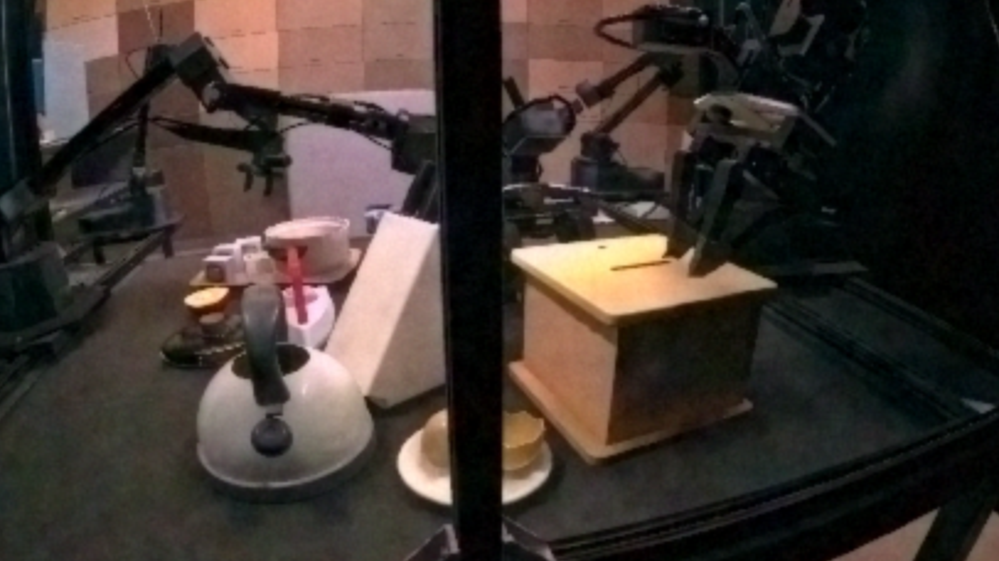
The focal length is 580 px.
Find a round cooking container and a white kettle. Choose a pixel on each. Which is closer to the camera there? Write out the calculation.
Round cooking container: pixel (311, 247), depth: about 71.1 cm
White kettle: pixel (286, 417), depth: about 33.4 cm
Comparison: 33.4 < 71.1
Closer to the camera: white kettle
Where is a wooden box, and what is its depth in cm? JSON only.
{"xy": [660, 362], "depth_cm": 36.9}
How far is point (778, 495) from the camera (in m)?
0.31
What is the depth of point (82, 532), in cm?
29.5
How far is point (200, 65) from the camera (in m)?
0.49
